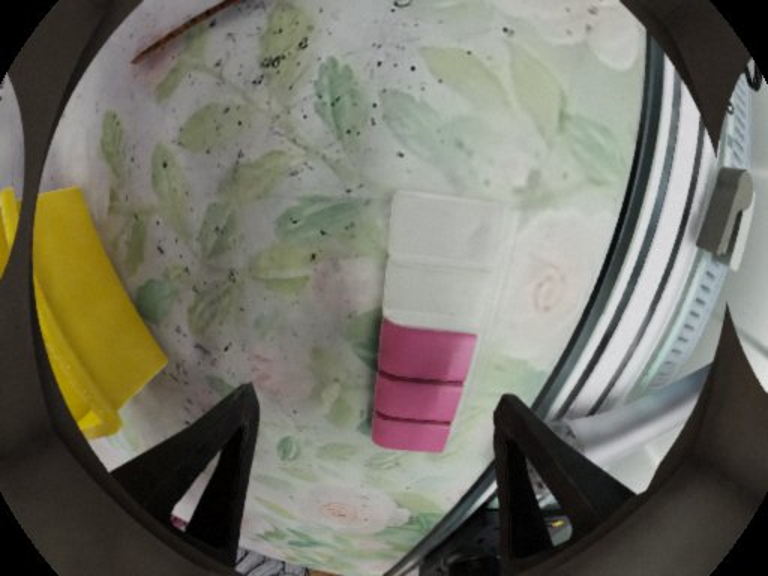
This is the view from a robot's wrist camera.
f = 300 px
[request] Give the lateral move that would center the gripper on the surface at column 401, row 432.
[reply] 1.2 cm right, more or less.
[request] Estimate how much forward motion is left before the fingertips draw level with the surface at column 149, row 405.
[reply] I'd say 5.2 cm.
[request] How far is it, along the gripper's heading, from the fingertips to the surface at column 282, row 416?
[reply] Roughly 4.8 cm ahead of the tips.
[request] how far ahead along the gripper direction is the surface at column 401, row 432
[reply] Roughly 2.8 cm ahead of the tips.
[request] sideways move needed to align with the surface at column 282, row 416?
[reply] 6.8 cm left, roughly.
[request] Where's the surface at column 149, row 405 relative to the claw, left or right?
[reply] Confirmed: left.
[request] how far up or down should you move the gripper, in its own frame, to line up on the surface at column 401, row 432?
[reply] You need 6.4 cm down.
